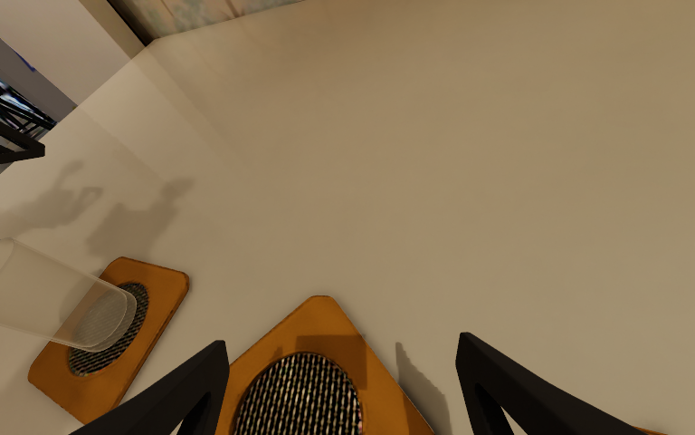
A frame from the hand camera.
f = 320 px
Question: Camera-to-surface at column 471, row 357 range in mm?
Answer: Its depth is about 94 millimeters.

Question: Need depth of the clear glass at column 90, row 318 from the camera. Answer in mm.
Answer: I'd estimate 290 millimeters.

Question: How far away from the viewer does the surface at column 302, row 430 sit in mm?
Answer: It's about 214 millimeters away.

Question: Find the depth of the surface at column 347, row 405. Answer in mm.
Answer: Its depth is about 213 millimeters.

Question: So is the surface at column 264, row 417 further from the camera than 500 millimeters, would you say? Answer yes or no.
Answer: no

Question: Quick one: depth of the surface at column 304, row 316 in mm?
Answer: Roughly 259 millimeters.

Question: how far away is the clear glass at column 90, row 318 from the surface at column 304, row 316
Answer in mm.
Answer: They're about 200 millimeters apart.

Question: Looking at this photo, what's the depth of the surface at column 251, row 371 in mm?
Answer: It's 248 millimeters away.

